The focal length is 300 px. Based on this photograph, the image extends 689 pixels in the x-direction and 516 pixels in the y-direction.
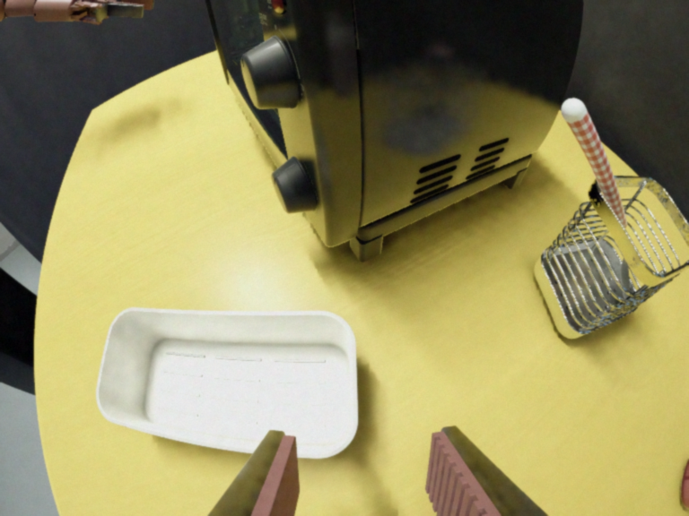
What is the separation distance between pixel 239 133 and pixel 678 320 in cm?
55.9

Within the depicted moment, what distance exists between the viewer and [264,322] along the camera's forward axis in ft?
0.529

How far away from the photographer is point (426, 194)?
0.652 feet

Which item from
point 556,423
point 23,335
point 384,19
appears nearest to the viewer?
point 384,19

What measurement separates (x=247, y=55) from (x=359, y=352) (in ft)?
0.585

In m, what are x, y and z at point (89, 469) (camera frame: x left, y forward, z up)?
(0.201, 0.131, -0.167)

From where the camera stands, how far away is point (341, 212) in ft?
0.547

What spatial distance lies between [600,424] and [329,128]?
266 mm

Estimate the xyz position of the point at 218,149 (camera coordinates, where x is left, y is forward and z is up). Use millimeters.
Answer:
(151, 321, 130)

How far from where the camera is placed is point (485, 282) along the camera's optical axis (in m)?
0.212

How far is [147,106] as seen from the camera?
17.17 inches

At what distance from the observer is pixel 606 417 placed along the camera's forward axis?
14.2 centimetres

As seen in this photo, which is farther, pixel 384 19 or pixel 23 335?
pixel 23 335

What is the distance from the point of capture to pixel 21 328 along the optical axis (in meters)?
0.264

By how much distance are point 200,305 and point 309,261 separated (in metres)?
0.093

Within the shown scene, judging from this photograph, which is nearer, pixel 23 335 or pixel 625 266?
pixel 625 266

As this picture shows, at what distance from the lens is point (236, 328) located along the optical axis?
16.9 cm
